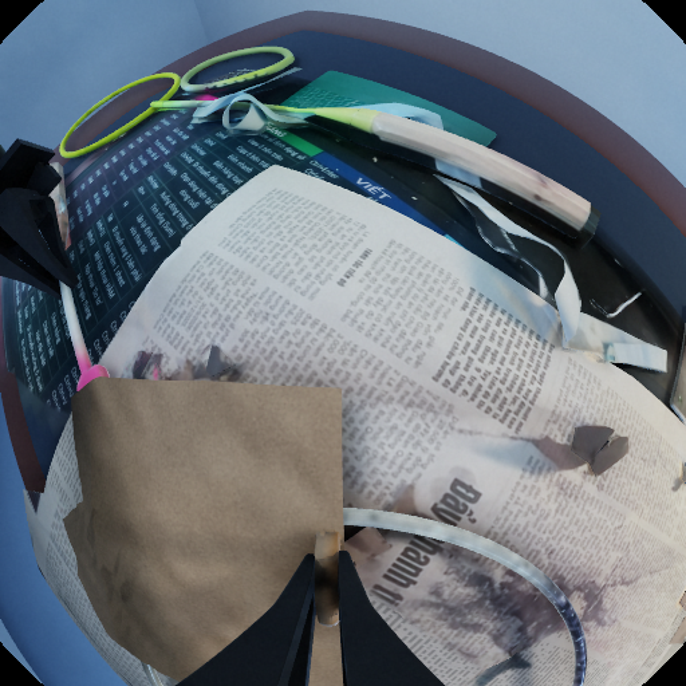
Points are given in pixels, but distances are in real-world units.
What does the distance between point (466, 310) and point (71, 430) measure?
9.15 inches

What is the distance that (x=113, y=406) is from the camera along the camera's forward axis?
11.9 cm

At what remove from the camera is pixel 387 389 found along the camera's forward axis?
0.416 feet

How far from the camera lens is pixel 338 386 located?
0.13m

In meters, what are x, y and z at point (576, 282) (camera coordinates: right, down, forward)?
(0.153, -0.040, 0.163)

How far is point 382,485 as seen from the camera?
0.378ft

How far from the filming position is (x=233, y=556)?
9.8 cm

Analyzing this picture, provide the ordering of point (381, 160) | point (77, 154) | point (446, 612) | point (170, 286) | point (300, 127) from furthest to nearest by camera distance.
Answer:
point (77, 154) → point (300, 127) → point (381, 160) → point (170, 286) → point (446, 612)

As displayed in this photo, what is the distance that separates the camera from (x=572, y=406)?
0.408 ft

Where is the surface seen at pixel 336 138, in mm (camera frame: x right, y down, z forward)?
(-5, -163, 214)

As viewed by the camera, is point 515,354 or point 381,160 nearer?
point 515,354

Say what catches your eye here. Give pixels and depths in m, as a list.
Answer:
- racket (282, 63): 0.260 m

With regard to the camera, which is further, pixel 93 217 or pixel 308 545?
pixel 93 217

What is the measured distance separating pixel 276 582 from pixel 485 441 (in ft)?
0.34

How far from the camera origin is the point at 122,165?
227mm

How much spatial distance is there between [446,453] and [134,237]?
24.3 centimetres

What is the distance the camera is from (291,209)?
6.33 inches

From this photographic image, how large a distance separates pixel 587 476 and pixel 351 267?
0.16m
